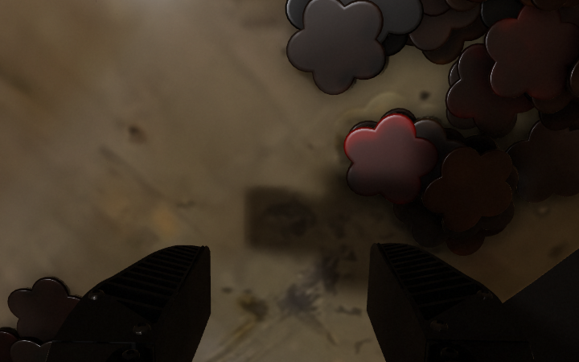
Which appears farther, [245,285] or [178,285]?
[245,285]

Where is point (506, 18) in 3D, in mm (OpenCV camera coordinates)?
(87, -65, 215)

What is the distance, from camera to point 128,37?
228 mm

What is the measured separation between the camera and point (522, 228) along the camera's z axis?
0.260 metres

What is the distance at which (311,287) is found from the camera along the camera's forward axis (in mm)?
270

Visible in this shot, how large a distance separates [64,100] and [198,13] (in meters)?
0.071

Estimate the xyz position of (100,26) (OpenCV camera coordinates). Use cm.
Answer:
(-8.0, -6.5, 22.7)

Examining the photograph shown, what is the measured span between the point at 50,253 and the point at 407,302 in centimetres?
19.5

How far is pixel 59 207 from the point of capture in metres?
0.255

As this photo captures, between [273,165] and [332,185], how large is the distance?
0.029m

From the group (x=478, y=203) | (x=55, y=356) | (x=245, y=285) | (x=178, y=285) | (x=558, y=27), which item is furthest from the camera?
(x=245, y=285)

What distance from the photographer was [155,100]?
237 mm

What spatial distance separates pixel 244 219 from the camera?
25.7cm

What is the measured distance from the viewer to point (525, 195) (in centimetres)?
25.0

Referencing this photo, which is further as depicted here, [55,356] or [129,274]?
[129,274]

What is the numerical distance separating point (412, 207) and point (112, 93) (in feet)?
0.475

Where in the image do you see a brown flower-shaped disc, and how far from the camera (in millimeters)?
(489, 195), 237 millimeters

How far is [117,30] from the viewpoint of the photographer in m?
0.227
